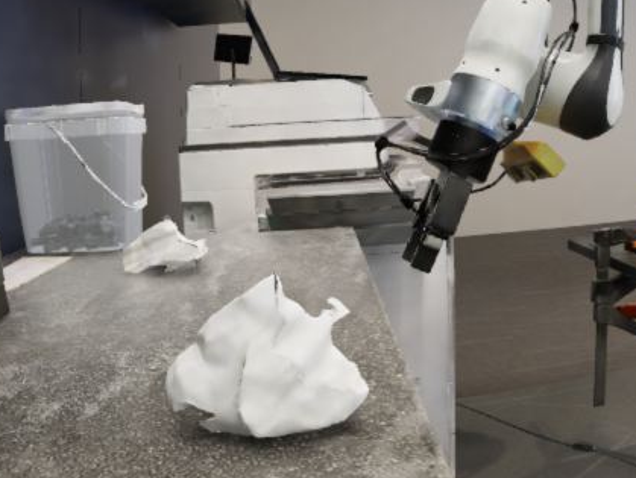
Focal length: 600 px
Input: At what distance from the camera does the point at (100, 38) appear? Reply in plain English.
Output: Along the camera's viewing axis, the point at (100, 38) is 1.482m out.
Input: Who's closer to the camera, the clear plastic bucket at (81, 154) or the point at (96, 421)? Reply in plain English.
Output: Of the point at (96, 421) and the clear plastic bucket at (81, 154), the one nearer the lens is the point at (96, 421).
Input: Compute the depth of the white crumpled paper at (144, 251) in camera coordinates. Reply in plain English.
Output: The distance between the lens and the white crumpled paper at (144, 251) is 0.849m.
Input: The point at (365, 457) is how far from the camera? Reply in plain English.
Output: The point at (365, 457) appears at a camera distance of 0.344m.
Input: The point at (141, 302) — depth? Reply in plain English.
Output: Along the camera's viewing axis, the point at (141, 302) is 0.697m out.
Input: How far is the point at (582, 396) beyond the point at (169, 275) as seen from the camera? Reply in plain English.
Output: Along the optical axis, the point at (582, 396) is offset behind the point at (169, 275) by 1.242m.
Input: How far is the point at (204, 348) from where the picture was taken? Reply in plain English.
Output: The point at (204, 348) is at a depth of 0.377m.
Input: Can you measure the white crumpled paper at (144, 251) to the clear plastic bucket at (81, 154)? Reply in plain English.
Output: The actual distance between the white crumpled paper at (144, 251) and the clear plastic bucket at (81, 154) is close to 0.237m.
